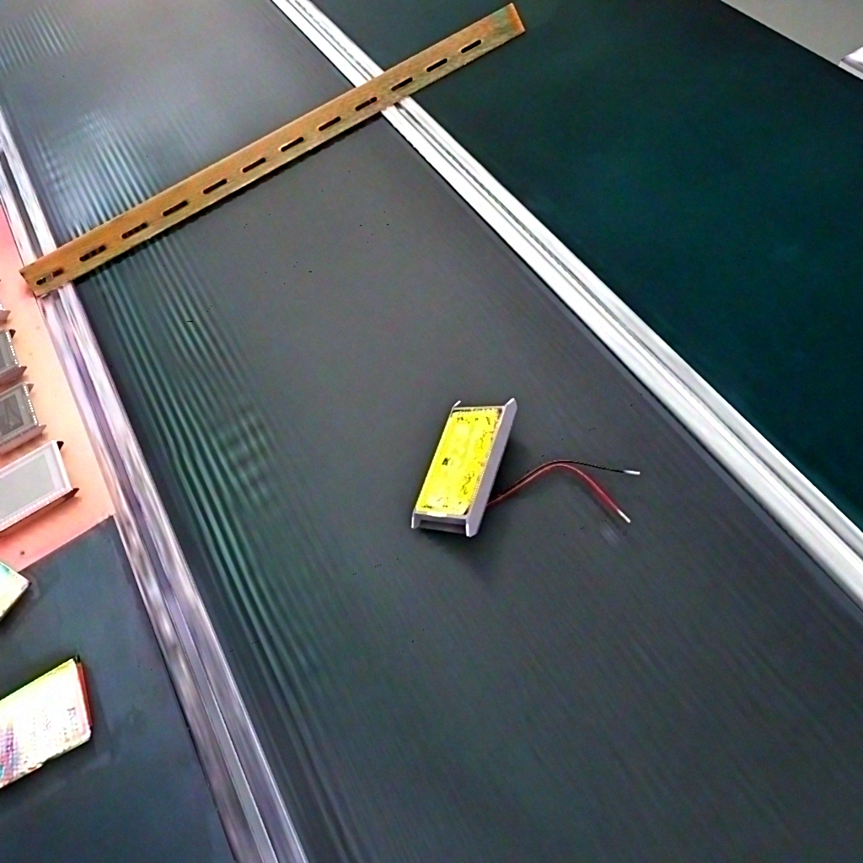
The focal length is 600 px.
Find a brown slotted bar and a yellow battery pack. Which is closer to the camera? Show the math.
Brown slotted bar: pixel (488, 27), depth ~ 73.0 cm
Yellow battery pack: pixel (473, 466), depth ~ 45.9 cm
Compare the depths: 45.9 < 73.0
Answer: yellow battery pack
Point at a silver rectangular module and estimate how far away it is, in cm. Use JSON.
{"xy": [39, 470], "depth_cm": 53.0}
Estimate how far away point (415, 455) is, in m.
0.51
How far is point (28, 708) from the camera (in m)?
0.44
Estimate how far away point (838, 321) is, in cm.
50.9
